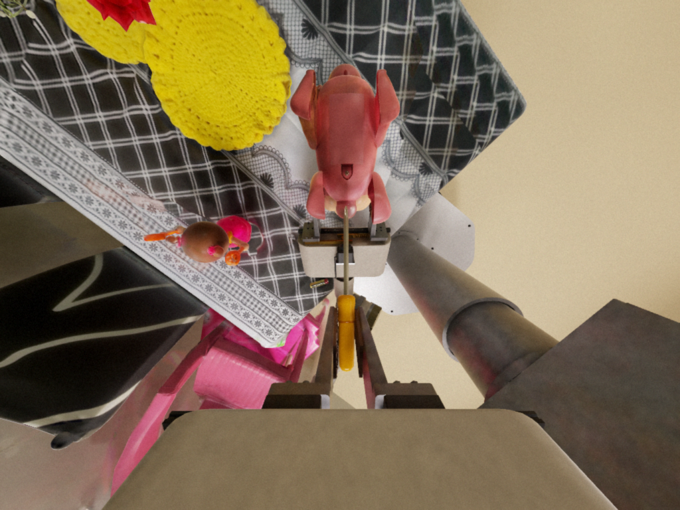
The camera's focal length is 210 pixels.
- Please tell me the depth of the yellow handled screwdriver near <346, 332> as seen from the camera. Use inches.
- 6.6 inches, roughly.
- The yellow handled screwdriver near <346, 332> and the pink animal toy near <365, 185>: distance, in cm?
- About 13.9 centimeters.
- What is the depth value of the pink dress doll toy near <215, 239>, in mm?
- Maybe 374 millimeters.
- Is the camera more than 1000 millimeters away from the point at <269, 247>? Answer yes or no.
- No.
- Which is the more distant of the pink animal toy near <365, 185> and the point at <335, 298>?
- The point at <335, 298> is further away.
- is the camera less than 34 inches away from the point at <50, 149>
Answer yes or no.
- Yes.
